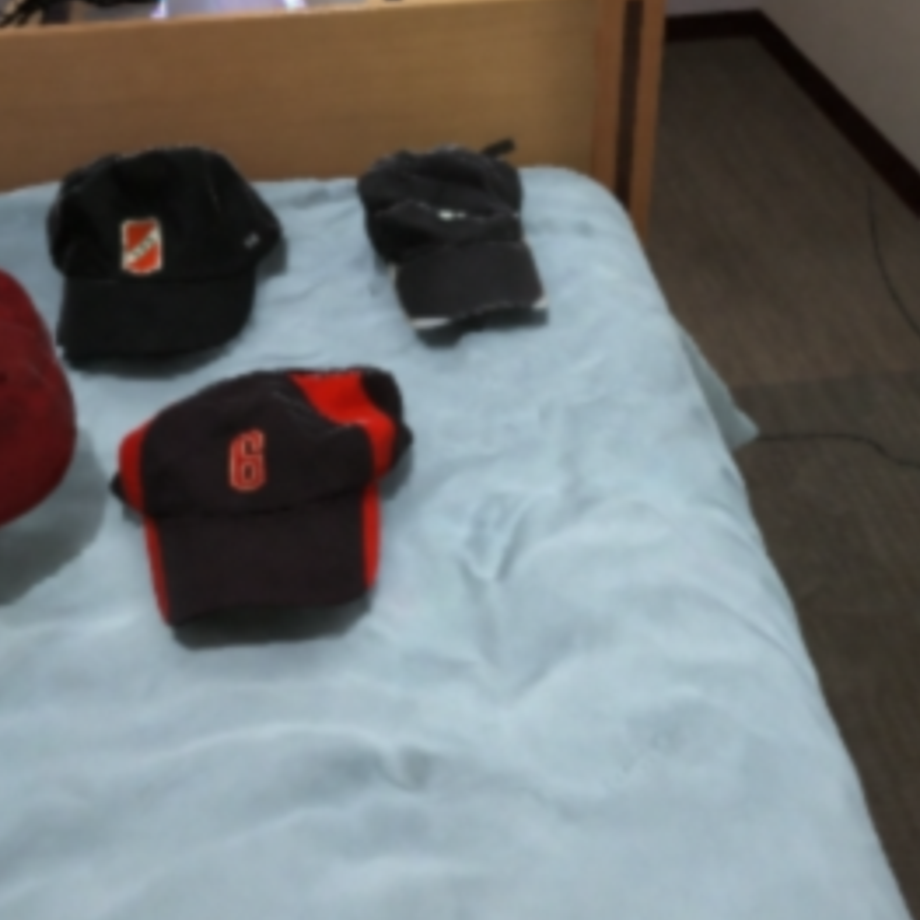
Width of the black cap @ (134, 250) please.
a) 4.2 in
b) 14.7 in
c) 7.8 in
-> c
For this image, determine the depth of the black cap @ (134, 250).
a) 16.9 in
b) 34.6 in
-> b
